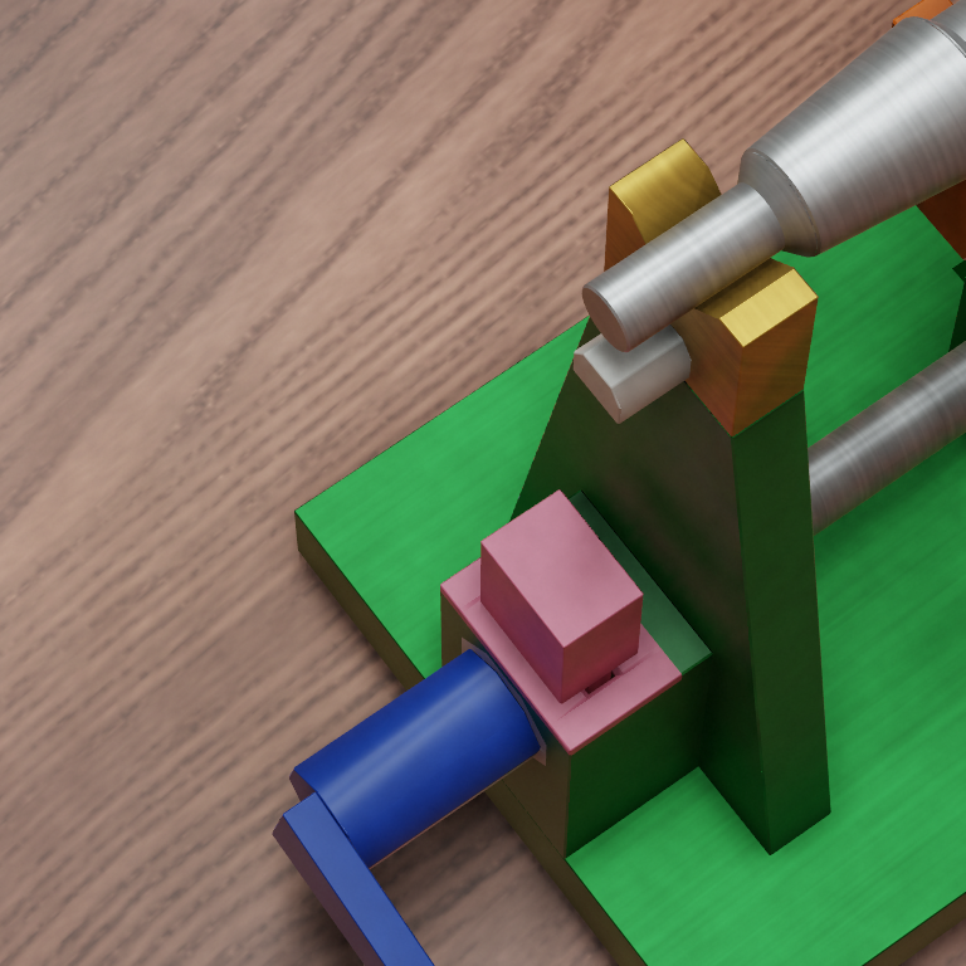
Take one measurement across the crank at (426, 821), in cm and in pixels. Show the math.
Actual span ≈ 3.9 cm
Edge pixels: (317, 899), (538, 743)
Apparent span = √((538 − 317)² + (899 − 743)²) = 271 px
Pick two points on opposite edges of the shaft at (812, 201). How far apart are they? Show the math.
Actual span ≈ 1.7 cm
Edge pixels: (759, 138), (845, 241)
Apparent span = √((845 − 759)² + (241 − 138)²) = 134 px
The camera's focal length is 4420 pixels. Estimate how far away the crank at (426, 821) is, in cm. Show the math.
Distance = focal length × actual span ÷ apparent span = 4420 × 3.9 ÷ 271 = 63.6 cm
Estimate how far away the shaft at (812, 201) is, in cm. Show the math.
Distance = focal length × actual span ÷ apparent span = 4420 × 1.7 ÷ 134 = 56.1 cm
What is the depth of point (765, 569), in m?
0.605
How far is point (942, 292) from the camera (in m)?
0.712
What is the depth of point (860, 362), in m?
0.708
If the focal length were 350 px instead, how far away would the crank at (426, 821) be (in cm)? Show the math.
Distance = focal length × actual span ÷ apparent span = 350 × 3.9 ÷ 271 = 5.0 cm
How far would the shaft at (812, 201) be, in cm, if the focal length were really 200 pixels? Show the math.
Distance = focal length × actual span ÷ apparent span = 200 × 1.7 ÷ 134 = 2.5 cm
